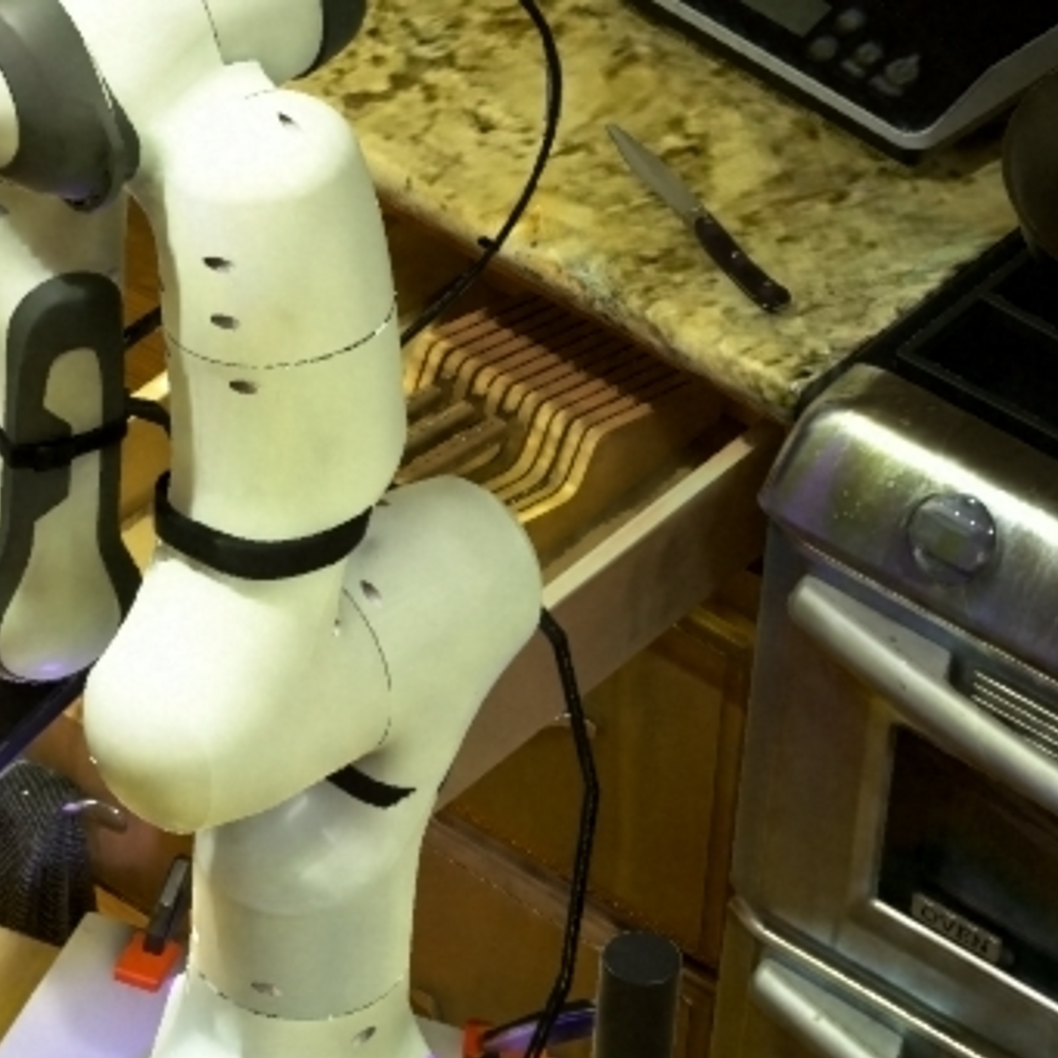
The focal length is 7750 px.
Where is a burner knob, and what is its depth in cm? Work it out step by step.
Location: (960, 535)
Endpoints: (952, 494), (952, 586)
Apparent span = 586 - 494 = 92 px
True span ~ 5.0 cm
Depth = focal length * true span / apparent span = 7750 * 5.0 / 92 = 421.2 cm
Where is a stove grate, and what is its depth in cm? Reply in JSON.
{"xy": [1031, 324], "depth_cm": 428.9}
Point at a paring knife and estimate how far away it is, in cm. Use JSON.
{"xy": [736, 265], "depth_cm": 434.8}
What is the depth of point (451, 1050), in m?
4.064
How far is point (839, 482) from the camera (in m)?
4.245
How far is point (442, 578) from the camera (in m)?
3.738
